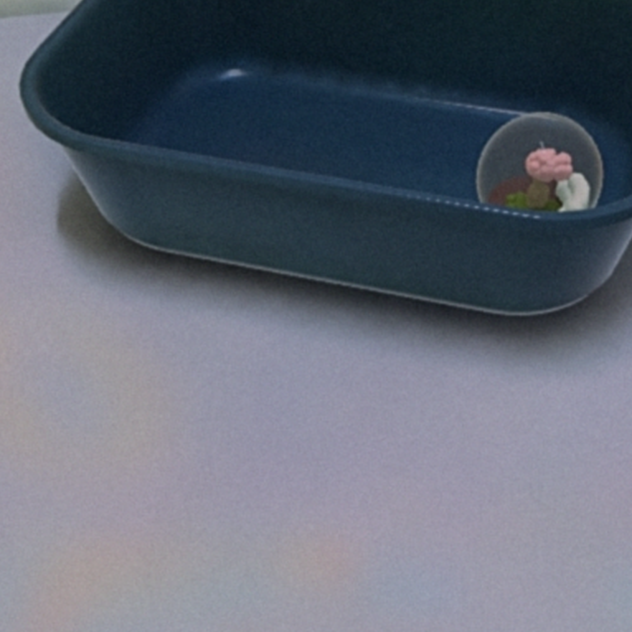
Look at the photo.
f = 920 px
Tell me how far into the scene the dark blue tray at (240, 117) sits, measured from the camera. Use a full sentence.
The depth of the dark blue tray at (240, 117) is 448 mm.
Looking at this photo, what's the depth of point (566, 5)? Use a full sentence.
Point (566, 5) lies at roughly 410 mm from the camera.
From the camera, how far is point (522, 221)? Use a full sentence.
The distance between the lens and point (522, 221) is 298 mm.
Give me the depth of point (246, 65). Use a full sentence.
The distance between the camera and point (246, 65) comes out to 472 mm.
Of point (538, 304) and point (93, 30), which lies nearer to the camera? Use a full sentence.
Measured from the camera, the closer of point (538, 304) and point (93, 30) is point (538, 304).
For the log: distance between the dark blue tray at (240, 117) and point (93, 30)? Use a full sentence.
In the real scene, the dark blue tray at (240, 117) and point (93, 30) are separated by 74 mm, point to point.
